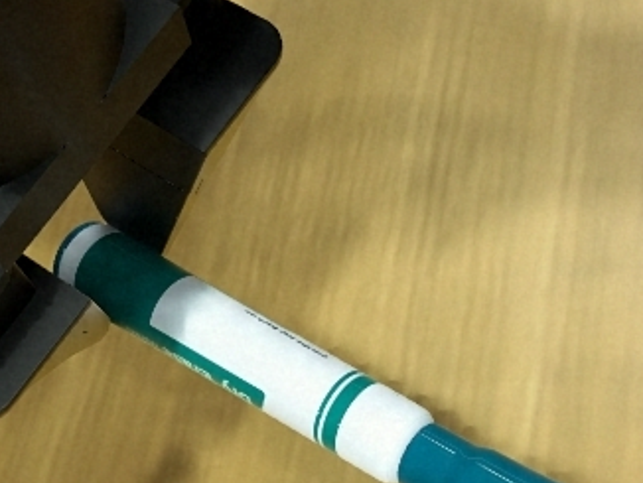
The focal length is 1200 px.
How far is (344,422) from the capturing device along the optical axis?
23.0 centimetres

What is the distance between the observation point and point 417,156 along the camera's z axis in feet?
1.115

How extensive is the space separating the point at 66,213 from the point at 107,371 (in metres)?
0.063

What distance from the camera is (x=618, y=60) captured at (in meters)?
0.334

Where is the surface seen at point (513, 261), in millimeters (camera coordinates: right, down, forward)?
(49, 5, 311)

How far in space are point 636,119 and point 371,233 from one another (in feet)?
0.248

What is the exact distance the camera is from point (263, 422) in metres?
0.310

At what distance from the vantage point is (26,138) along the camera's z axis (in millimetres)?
172

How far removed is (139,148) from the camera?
0.767 feet

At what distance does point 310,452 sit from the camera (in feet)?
0.986

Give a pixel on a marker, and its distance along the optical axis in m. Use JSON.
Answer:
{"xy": [283, 379], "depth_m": 0.238}

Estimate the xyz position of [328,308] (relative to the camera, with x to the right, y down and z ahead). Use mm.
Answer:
(2, 18, 322)

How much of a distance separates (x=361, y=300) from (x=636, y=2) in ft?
0.376

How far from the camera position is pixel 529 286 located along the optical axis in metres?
0.305

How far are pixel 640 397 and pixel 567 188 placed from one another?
6.3 centimetres
